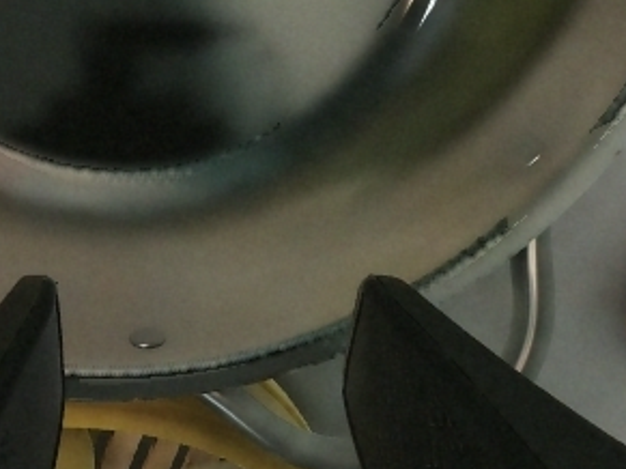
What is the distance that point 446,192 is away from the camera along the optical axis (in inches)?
7.30

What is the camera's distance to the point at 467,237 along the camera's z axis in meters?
0.168

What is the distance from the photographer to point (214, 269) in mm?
186

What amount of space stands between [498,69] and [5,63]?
0.149 meters

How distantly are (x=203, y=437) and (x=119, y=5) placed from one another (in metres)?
0.131

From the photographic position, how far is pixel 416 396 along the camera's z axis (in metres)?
0.081

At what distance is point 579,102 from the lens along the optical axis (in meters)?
0.173

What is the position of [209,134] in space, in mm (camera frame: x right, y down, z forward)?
(-36, -34, 205)

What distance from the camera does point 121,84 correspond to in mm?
190

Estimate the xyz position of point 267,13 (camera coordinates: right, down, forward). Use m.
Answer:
(-0.016, -0.072, 0.199)

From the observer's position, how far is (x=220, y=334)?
0.162 metres

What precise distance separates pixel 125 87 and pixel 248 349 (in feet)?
0.312

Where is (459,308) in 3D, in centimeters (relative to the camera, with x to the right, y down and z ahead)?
(5.1, 2.7, 26.0)

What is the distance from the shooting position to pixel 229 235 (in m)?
0.196

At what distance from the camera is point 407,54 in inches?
8.33
